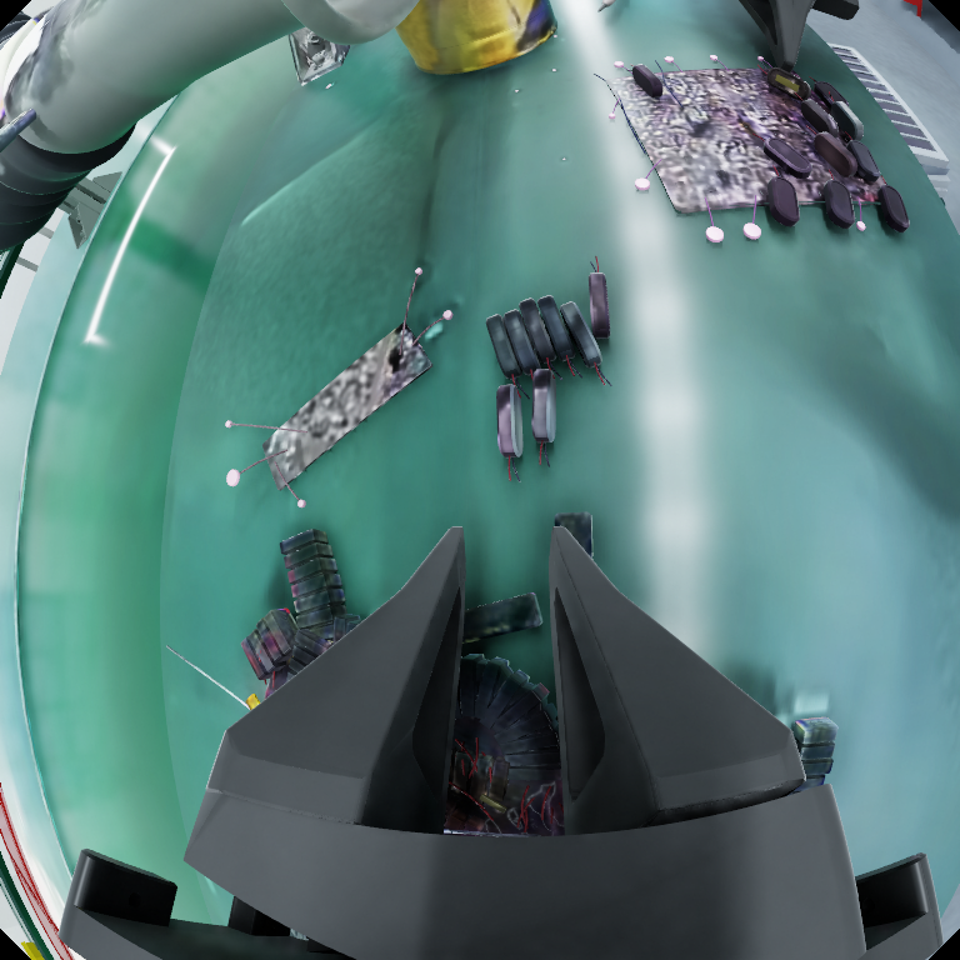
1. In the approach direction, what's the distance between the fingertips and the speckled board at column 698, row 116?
11.4 centimeters.
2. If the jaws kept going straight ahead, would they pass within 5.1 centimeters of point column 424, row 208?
No.
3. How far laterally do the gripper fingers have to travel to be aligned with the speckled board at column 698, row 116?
Right: 7.8 centimeters.
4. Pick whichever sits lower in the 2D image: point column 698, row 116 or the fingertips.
The fingertips.
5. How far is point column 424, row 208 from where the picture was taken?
16.5 centimeters.
